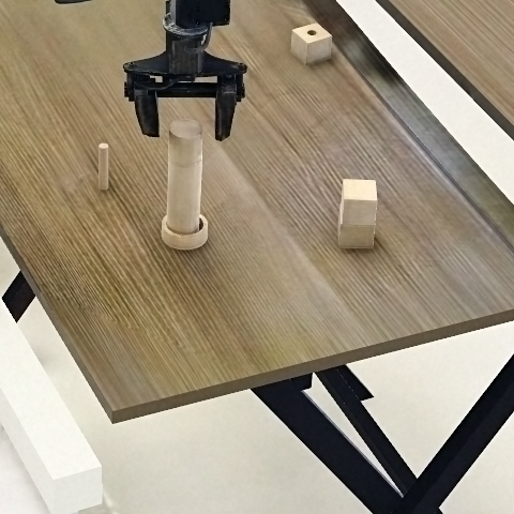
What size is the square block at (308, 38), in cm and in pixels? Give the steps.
Real size ≈ 3.9 cm
Edge pixels: (305, 25), (316, 63)
Size in pixels = √((316 - 305)² + (63 - 25)²) = 40 px
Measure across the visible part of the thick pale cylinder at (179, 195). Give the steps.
Real size ≈ 2.9 cm
Edge pixels: (167, 195), (200, 196)
Size in pixels = √((200 - 167)² + (196 - 195)²) = 33 px
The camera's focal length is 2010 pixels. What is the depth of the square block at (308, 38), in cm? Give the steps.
Depth = focal length · real size / size in pixels = 2010 · 3.9 / 40 = 196.0 cm
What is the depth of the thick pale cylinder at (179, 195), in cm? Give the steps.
Depth = focal length · real size / size in pixels = 2010 · 2.9 / 33 = 176.6 cm
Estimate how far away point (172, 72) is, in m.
1.664
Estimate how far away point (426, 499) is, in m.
1.828
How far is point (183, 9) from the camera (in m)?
1.622
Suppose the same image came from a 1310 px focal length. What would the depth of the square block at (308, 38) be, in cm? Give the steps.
Depth = focal length · real size / size in pixels = 1310 · 3.9 / 40 = 127.7 cm
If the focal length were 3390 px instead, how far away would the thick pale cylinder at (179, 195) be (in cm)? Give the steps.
Depth = focal length · real size / size in pixels = 3390 · 2.9 / 33 = 297.9 cm
